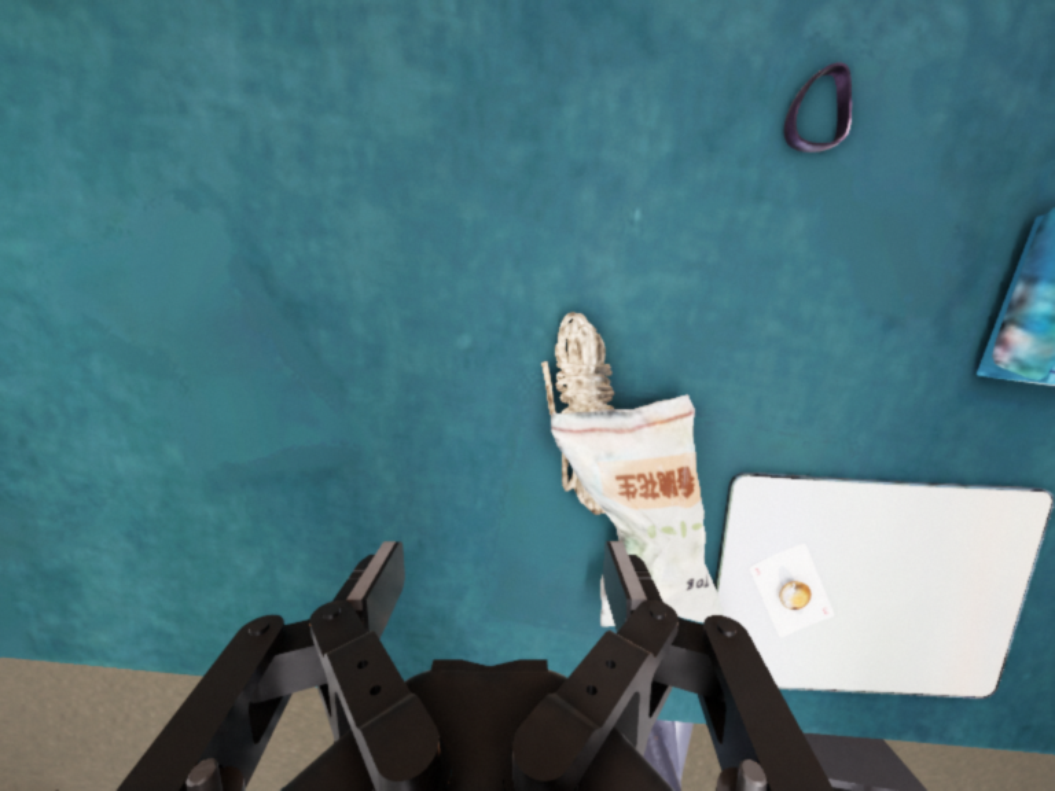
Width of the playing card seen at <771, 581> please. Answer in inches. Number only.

2.3

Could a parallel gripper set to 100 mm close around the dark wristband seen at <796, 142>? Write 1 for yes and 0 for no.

1

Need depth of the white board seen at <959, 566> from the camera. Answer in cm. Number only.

37.7

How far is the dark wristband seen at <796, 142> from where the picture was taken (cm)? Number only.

30.8

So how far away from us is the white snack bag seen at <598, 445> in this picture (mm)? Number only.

310

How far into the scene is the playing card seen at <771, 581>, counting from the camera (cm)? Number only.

37.9

